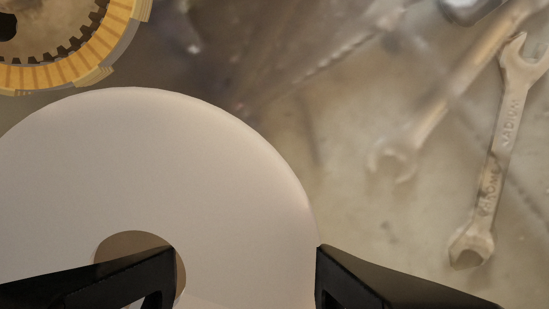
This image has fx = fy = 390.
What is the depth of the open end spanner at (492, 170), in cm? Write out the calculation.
Real size ≈ 12.6 cm
Edge pixels: (463, 269), (526, 58)
Size in the image = √((526 − 463)² + (269 − 58)²) = 220 px
Distance from the camera = focal length × real size ÷ size in the image = 390 × 12.6 ÷ 220 = 22.3 cm
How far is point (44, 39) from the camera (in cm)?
18.9
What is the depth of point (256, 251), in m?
0.126
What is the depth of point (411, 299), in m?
0.064
